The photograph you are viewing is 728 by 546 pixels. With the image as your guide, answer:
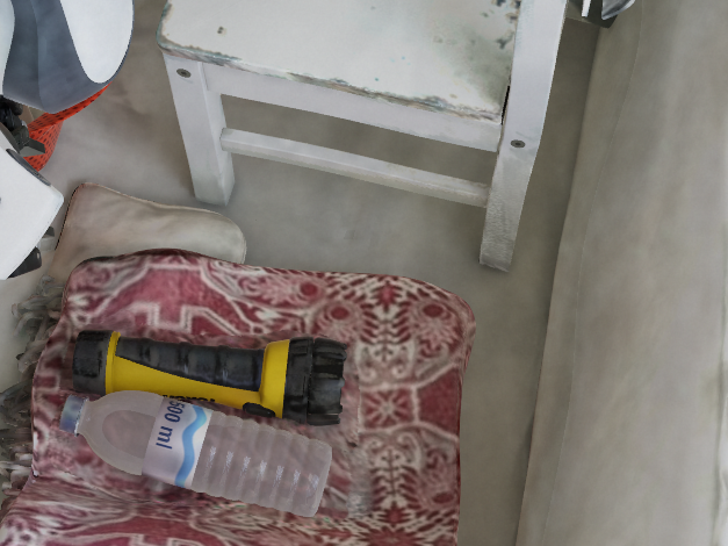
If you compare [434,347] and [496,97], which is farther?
[434,347]

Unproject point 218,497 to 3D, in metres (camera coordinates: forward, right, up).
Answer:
(1.122, -0.107, -0.165)

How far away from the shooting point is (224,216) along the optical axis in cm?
132.1

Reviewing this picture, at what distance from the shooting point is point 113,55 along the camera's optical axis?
832mm

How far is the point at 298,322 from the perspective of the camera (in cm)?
120.9

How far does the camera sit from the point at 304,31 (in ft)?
3.77

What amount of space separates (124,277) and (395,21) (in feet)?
0.94

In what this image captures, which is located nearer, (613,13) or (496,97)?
(613,13)

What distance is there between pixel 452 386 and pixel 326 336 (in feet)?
0.35

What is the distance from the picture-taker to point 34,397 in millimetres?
1160

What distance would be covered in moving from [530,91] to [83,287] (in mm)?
386

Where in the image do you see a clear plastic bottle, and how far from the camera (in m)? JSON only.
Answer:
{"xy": [142, 446], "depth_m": 1.099}

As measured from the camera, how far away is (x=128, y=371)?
1144 millimetres

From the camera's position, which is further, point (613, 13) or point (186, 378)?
point (186, 378)

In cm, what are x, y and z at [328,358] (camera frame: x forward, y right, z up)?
(114.7, -2.7, -6.4)

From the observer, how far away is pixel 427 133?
3.853 ft

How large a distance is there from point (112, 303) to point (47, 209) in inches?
11.48

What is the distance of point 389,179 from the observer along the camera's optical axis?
50.10 inches
